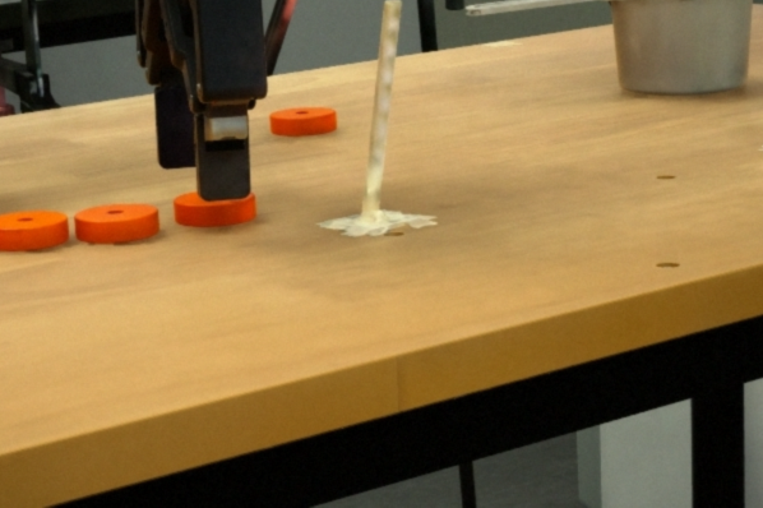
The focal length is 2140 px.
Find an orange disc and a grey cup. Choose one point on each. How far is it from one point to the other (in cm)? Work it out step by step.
Orange disc: at (299, 120), depth ≈ 116.2 cm
Grey cup: at (693, 56), depth ≈ 122.1 cm
Difference across the image ≈ 22.7 cm
Depth difference = 122.1 - 116.2 = 5.9 cm
Distance = √(difference across the image² + depth difference²) = √(22.7² + 5.9²) = 23.5 cm
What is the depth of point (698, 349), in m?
0.865
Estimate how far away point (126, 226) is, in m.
0.921
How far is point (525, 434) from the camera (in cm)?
81.7
